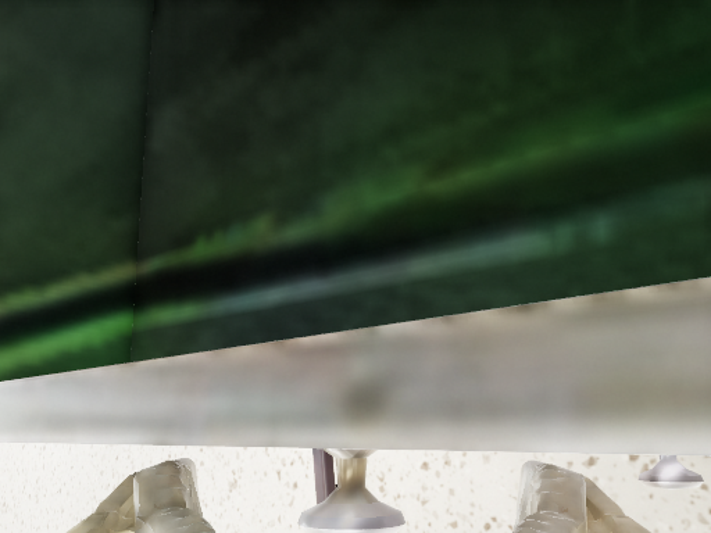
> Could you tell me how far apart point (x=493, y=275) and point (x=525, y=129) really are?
5 cm
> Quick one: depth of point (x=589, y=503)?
14 cm
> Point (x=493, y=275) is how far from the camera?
24 cm
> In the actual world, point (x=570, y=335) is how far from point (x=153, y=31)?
43 cm
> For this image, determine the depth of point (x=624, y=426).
8 cm
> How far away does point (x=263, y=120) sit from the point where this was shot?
35 cm
